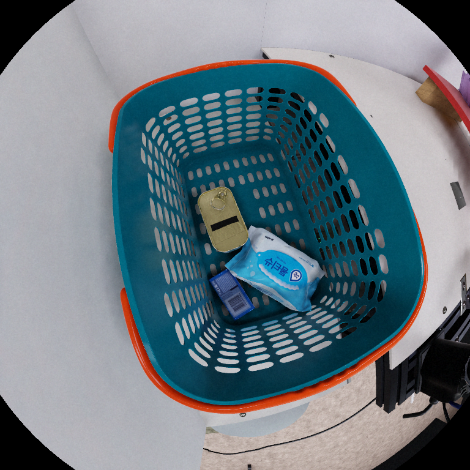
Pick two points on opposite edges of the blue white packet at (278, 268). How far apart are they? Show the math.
True size ≈ 8.5 cm
Opposite edges: (264, 293), (292, 246)
Size in the image = √((292 − 264)² + (293 − 246)²) = 55 px
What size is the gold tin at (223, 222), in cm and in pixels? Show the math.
True size ≈ 10.2 cm
Opposite edges: (210, 189), (235, 250)
Size in the image = √((235 − 210)² + (250 − 189)²) = 66 px
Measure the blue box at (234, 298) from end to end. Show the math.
True size ≈ 7.8 cm
Opposite edges: (218, 273), (244, 314)
Size in the image = √((244 − 218)² + (314 − 273)²) = 49 px
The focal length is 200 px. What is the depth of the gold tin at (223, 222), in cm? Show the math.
Distance = focal length × true size / size in the image = 200 × 10.2 / 66 = 30.9 cm
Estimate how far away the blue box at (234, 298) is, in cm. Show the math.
Distance = focal length × true size / size in the image = 200 × 7.8 / 49 = 31.8 cm
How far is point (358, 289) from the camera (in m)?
0.221
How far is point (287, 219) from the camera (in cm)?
34.4
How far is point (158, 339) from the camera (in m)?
0.128
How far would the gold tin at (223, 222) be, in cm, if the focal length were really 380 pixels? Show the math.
Distance = focal length × true size / size in the image = 380 × 10.2 / 66 = 58.7 cm
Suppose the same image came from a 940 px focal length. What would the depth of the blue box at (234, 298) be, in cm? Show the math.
Distance = focal length × true size / size in the image = 940 × 7.8 / 49 = 149.6 cm
